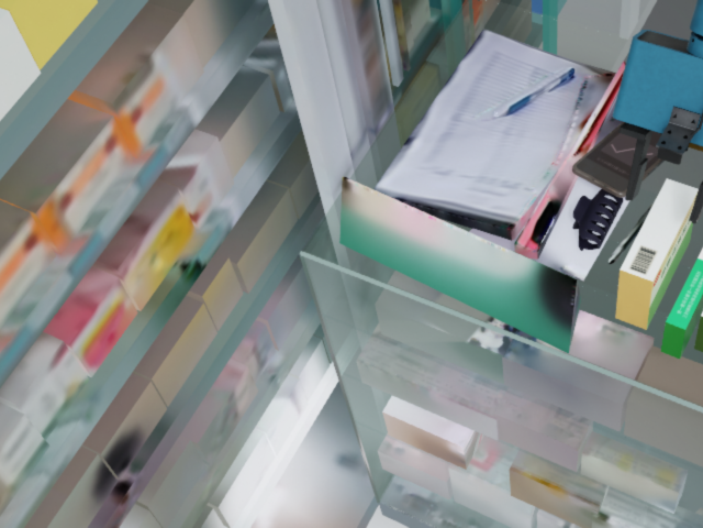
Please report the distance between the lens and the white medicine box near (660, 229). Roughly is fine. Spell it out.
One hundred twenty-six centimetres
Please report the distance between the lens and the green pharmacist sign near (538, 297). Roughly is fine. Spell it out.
One hundred twenty-eight centimetres
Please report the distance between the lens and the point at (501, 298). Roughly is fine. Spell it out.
One hundred thirty-two centimetres
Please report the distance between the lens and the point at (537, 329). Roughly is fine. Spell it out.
One hundred thirty-one centimetres
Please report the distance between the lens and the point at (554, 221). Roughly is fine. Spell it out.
One hundred thirty-nine centimetres
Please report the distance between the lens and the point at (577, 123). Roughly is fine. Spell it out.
One hundred forty-six centimetres
